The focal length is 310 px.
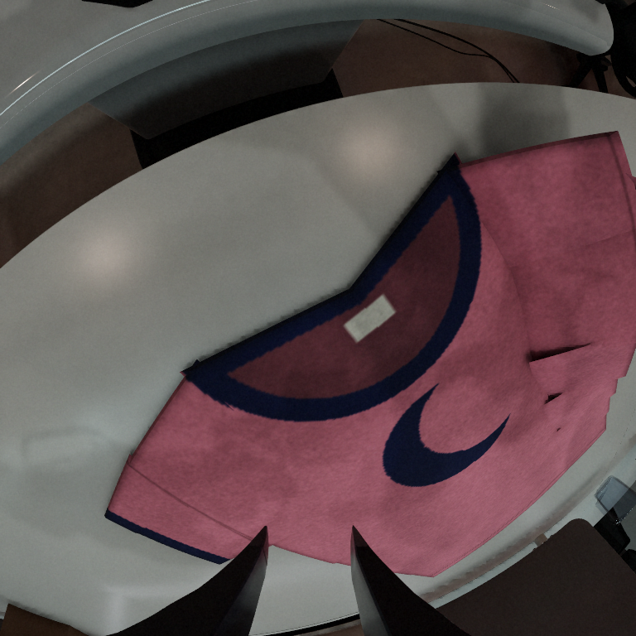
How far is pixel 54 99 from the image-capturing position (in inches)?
3.36

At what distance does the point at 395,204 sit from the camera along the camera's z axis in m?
0.129

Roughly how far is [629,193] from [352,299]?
0.482ft

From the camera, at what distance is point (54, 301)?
4.30 inches

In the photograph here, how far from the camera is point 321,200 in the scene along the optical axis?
0.401 ft

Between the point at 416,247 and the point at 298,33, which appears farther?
the point at 298,33

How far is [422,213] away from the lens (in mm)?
127

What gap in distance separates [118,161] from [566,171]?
0.963 meters

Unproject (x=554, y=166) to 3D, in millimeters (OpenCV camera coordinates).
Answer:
(102, -65, 96)

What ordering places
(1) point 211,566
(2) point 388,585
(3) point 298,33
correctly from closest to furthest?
1. (2) point 388,585
2. (1) point 211,566
3. (3) point 298,33

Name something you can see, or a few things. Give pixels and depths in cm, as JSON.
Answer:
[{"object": "clear cup", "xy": [616, 493], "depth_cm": 36.8}]

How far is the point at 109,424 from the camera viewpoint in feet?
0.444

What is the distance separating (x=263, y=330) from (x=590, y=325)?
0.606 feet

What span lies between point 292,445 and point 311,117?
0.517ft

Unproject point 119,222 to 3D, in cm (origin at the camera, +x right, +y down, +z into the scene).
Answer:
(-8.2, -4.0, 10.7)

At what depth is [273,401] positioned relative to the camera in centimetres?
14.4

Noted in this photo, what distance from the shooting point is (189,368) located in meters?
0.131

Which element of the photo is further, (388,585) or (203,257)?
(203,257)
